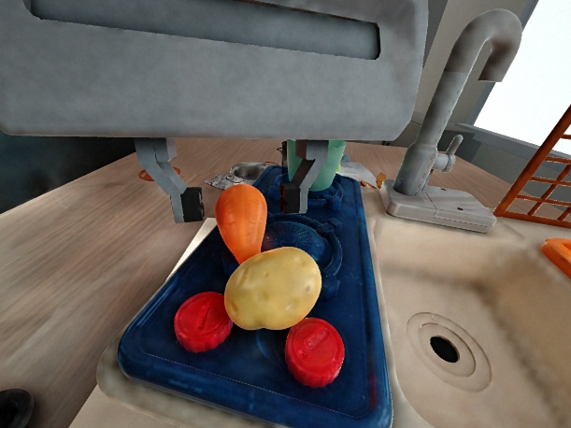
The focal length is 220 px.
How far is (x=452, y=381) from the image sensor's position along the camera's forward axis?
14.5 cm

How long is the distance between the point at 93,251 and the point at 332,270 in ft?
1.032

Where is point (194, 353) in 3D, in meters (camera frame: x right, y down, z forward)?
(-0.038, 0.059, 0.091)

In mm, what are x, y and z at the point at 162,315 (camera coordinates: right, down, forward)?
(-59, 48, 104)

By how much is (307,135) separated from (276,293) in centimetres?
8.2

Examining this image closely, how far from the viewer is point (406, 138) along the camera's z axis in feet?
5.486

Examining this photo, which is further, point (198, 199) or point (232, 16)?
point (198, 199)

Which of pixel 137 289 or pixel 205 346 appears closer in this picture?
pixel 205 346

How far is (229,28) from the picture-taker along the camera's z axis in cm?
9.5

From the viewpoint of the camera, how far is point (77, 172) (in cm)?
44.0

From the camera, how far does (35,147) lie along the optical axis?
0.366 m

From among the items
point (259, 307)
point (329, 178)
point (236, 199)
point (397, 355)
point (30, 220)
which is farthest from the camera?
point (30, 220)

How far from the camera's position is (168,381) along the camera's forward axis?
8.2 centimetres

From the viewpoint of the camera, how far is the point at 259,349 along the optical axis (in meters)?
0.095

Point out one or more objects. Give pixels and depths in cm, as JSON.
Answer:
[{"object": "yellow potato", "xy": [294, 276], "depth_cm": 8.9}, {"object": "orange carrot", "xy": [234, 219], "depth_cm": 12.1}]

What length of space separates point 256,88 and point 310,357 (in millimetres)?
119

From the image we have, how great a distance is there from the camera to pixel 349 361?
0.094 meters

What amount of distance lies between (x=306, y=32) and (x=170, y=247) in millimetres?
291
